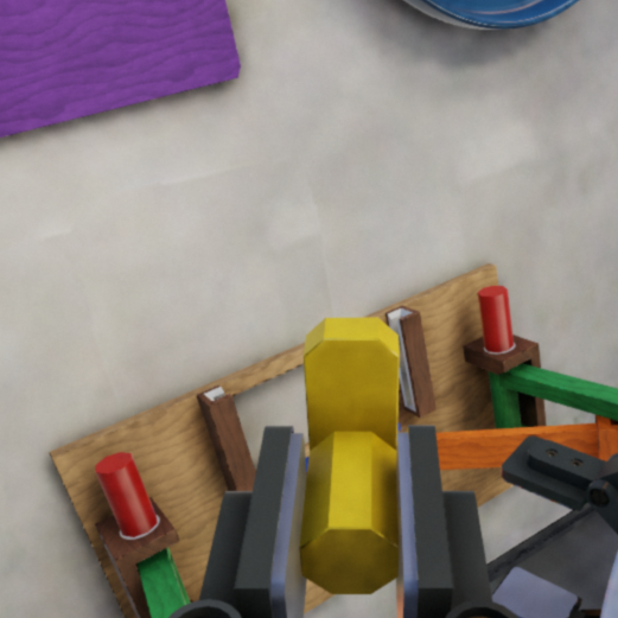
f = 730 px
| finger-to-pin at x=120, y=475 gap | 0.243 m. |
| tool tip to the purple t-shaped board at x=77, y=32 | 0.274 m. |
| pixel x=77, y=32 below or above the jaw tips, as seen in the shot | Above. |
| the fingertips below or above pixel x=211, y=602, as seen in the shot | Above. |
